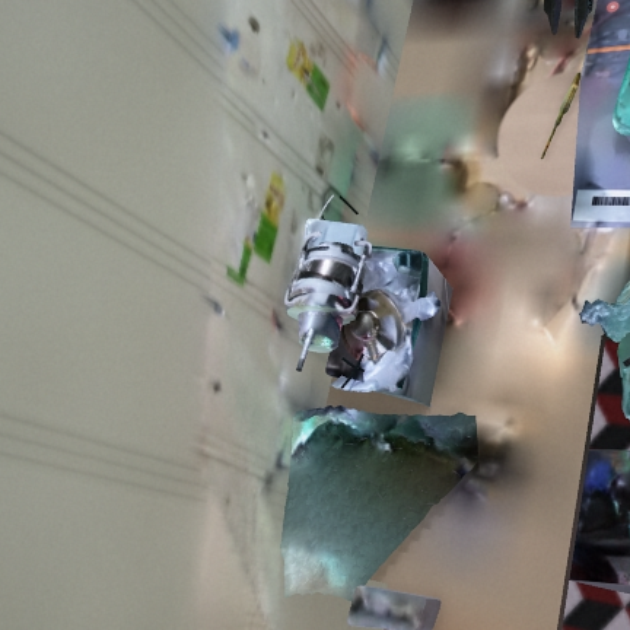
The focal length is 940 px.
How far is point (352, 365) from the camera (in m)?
1.090
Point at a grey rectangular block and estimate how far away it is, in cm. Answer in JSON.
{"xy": [366, 598], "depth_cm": 110.1}
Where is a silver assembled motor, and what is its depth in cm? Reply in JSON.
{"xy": [331, 253], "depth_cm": 106.6}
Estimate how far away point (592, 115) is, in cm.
119.5
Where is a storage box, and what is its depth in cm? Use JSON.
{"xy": [407, 286], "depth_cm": 110.6}
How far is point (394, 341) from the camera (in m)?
1.078
